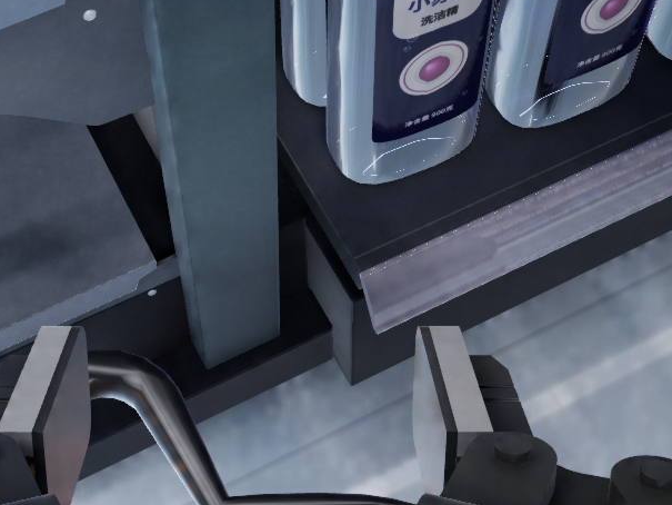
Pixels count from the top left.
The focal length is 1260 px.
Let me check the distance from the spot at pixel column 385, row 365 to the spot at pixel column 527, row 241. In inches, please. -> 6.4 in
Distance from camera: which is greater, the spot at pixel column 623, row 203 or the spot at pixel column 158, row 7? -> the spot at pixel column 623, row 203
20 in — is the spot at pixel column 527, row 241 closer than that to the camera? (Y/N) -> N
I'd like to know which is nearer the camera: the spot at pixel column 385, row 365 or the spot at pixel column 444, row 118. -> the spot at pixel column 444, row 118
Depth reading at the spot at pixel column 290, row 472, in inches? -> 33.1 in
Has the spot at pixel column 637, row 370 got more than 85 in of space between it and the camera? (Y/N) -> N
